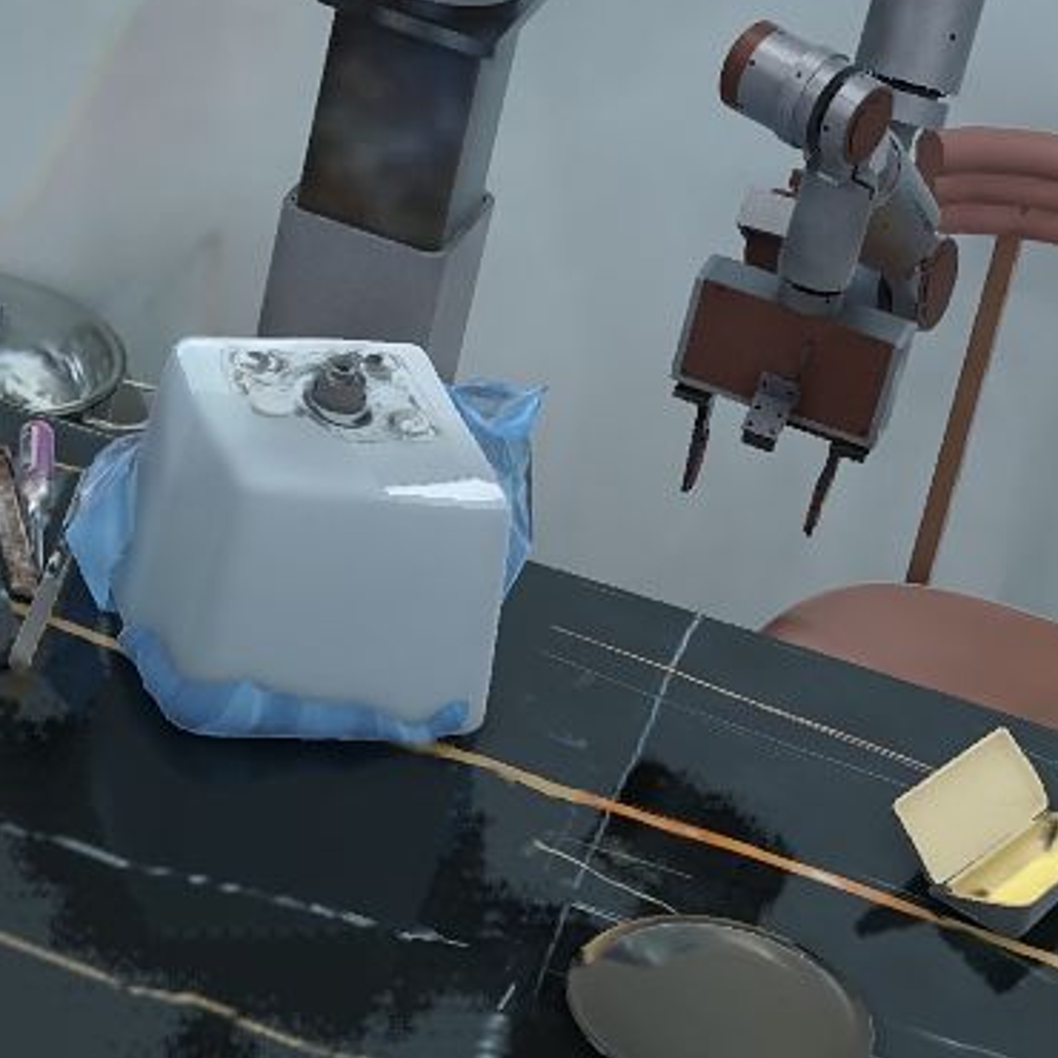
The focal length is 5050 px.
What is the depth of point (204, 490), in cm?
347.9
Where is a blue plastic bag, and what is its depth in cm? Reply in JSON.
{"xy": [224, 713], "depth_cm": 349.0}
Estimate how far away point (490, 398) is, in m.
3.733
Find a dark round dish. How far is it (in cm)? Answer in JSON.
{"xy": [701, 990], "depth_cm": 332.2}
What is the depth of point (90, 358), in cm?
464.9
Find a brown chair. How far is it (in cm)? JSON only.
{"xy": [1036, 184], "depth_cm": 436.8}
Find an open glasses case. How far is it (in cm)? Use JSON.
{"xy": [993, 813], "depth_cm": 361.9}
